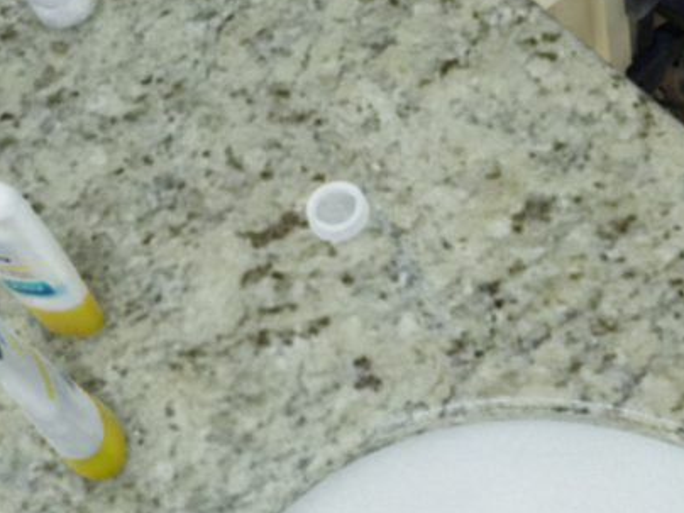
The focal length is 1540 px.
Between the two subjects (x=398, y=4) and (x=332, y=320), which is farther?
(x=398, y=4)

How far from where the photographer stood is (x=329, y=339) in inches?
29.78

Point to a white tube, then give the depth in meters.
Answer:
(38, 285), 0.738 meters

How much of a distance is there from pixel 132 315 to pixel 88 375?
3.7cm

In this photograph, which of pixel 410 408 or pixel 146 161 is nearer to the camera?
pixel 410 408

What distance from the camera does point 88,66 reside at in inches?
34.48

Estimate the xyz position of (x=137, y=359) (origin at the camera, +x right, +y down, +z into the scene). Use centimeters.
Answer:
(-10.1, 5.1, 77.4)

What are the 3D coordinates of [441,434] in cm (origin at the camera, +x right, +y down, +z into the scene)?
(4.8, 8.7, 74.8)

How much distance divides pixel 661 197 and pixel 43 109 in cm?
34.4

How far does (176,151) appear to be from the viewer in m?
0.834

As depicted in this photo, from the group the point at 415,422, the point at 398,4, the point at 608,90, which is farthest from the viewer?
the point at 398,4

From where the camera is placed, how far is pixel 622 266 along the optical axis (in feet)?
2.433

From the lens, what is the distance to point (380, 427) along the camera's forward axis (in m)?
0.727

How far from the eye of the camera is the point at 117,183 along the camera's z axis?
2.727ft

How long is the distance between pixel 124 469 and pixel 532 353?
0.666 ft

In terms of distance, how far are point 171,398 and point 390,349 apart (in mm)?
110

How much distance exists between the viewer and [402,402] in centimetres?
73.1

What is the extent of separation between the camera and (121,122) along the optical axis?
85.1 cm
